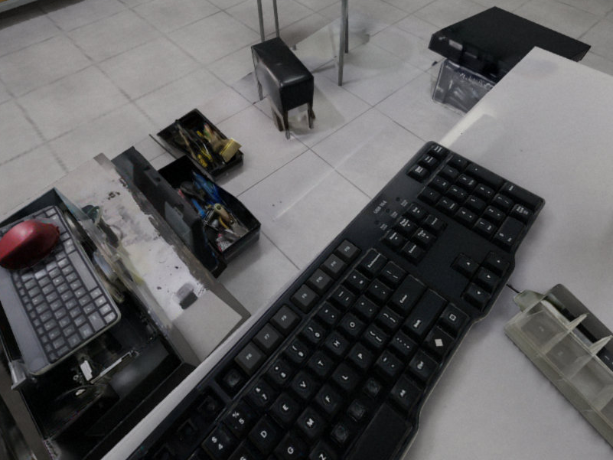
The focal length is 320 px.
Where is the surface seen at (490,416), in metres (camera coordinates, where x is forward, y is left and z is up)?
(0.237, -0.137, -0.140)

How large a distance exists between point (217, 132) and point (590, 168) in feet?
4.05

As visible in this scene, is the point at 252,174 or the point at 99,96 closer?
the point at 252,174

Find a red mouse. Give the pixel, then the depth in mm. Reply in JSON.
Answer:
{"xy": [17, 249], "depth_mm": 540}

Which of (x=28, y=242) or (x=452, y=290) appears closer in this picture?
(x=452, y=290)

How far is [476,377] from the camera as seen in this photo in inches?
9.86

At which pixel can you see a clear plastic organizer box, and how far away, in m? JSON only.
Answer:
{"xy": [587, 382], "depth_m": 0.204}

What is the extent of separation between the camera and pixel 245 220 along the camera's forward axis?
110.6 cm

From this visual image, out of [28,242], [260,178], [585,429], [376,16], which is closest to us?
[585,429]

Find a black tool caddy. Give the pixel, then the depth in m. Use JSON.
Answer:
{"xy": [211, 167], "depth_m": 1.272}

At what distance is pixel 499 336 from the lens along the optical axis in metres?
0.27

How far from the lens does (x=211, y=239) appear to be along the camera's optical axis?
1086 mm

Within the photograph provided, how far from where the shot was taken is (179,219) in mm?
815

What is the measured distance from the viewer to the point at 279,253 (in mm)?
1099

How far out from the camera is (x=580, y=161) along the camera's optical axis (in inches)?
14.38

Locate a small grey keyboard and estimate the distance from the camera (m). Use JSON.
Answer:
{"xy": [70, 291], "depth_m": 0.520}

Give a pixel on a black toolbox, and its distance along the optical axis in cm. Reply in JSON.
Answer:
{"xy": [176, 170], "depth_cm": 120.6}

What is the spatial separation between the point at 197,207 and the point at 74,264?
0.61 m

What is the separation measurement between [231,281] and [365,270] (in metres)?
0.83

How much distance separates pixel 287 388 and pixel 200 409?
0.06 meters

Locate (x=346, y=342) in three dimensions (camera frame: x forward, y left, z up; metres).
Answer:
(0.248, -0.031, -0.087)

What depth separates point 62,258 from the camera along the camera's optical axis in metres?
0.55
